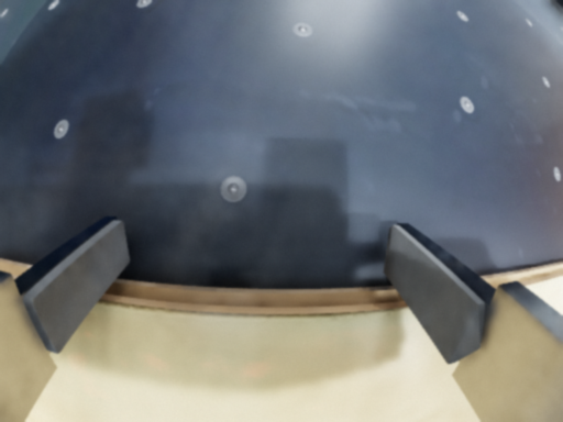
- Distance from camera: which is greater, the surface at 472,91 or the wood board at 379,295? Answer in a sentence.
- Of the two, the surface at 472,91 and the wood board at 379,295, the farther is the surface at 472,91.
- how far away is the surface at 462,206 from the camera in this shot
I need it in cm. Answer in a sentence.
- In camera coordinates, the surface at 462,206 has a depth of 9.4 cm.
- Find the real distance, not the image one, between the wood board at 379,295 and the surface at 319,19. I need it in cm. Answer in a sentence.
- The distance separating the wood board at 379,295 and the surface at 319,19 is roughly 11.5 cm.
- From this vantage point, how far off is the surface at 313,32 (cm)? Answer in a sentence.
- The distance from the camera to the surface at 313,32 is 9.9 cm.
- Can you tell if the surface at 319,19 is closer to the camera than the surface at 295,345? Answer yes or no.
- No
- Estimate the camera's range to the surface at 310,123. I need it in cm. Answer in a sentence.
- The photo places the surface at 310,123 at a depth of 9.3 cm.
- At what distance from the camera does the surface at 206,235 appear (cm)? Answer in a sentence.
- As far as I can tell, the surface at 206,235 is 8.5 cm from the camera.
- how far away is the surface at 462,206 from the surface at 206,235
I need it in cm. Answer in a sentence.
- The surface at 206,235 and the surface at 462,206 sit about 9.8 cm from each other.
